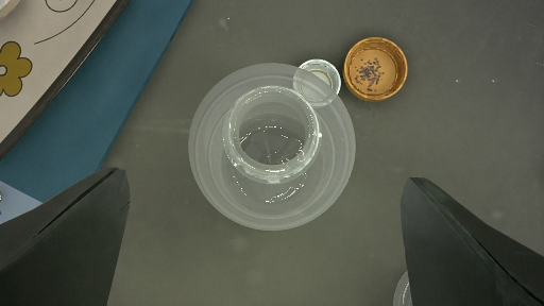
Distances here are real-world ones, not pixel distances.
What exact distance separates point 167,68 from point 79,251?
10.93 inches

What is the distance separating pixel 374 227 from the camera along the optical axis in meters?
0.38

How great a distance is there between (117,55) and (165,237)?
122mm

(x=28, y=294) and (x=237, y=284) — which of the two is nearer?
(x=28, y=294)

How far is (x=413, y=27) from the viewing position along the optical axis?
0.39 meters

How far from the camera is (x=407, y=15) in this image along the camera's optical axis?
388 millimetres

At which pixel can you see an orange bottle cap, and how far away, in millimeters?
(364, 66), 383 millimeters

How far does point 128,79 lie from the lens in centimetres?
37.9

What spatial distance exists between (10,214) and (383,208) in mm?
239

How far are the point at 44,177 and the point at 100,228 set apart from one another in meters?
0.26

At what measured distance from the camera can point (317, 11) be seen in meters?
0.39

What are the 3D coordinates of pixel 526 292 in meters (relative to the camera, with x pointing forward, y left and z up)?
(0.085, -0.037, -0.021)

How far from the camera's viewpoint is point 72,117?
377mm

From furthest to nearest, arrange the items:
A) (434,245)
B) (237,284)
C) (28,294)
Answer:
(237,284) > (434,245) > (28,294)

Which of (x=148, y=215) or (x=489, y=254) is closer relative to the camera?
(x=489, y=254)

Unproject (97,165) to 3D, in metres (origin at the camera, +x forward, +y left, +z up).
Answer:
(0.373, 0.112, -0.008)

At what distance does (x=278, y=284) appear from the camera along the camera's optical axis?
0.37 meters

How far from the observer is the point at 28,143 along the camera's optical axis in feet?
1.24

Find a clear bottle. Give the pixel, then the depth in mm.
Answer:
(289,134), 380 mm
